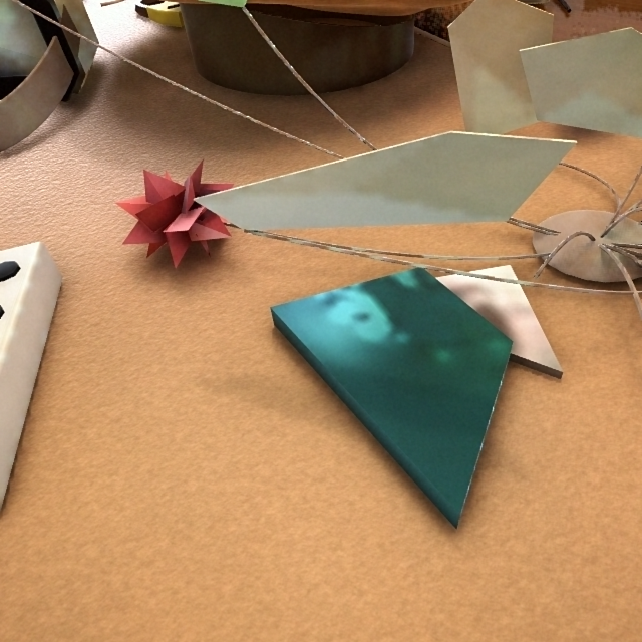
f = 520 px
Checking: how far is the dark teal slab located at <382, 373> from my camera right now? Report lengths in cm.
17.2 cm
Distance between the spot at <4, 103> and the dark teal slab located at <382, 373> please
Report lengths in cm.
30.7 cm
farther from camera: the spot at <410, 389> than the spot at <95, 640>? Answer yes or no.
Yes
